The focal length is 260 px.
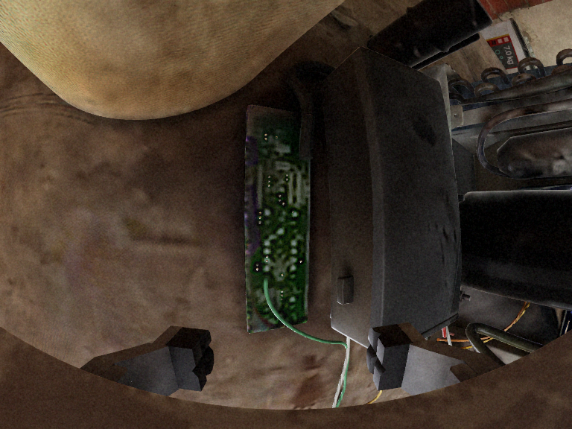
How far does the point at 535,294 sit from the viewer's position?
125 mm

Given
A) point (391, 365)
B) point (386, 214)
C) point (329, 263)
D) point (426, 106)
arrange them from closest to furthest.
point (391, 365) < point (386, 214) < point (426, 106) < point (329, 263)

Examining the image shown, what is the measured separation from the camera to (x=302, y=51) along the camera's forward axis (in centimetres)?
16.1

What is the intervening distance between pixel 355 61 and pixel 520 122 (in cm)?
18.4

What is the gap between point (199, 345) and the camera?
0.072 metres

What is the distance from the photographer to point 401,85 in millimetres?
131

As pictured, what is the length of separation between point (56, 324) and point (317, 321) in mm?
176

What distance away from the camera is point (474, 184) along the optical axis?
273mm

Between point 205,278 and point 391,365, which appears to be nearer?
point 391,365

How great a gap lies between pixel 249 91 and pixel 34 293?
0.182 metres

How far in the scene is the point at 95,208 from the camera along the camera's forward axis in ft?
0.362

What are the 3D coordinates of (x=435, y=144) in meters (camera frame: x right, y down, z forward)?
(0.096, -0.045, 0.140)

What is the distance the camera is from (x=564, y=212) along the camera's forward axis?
0.352ft

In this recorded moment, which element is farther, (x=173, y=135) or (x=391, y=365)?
(x=173, y=135)

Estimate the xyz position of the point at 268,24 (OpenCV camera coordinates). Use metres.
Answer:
(-0.005, -0.056, 0.061)

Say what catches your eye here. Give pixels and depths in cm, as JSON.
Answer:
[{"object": "black box", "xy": [393, 276], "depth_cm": 11.8}, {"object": "green circuit board", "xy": [274, 185], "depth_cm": 14.7}]

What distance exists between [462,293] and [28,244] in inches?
14.14

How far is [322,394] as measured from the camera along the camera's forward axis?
0.599 feet
